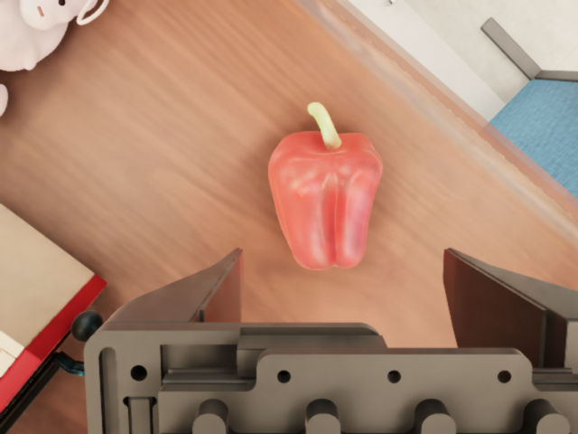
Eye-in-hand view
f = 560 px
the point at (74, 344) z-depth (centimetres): 30.8
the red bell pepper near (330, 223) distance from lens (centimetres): 24.3
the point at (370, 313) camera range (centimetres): 30.2
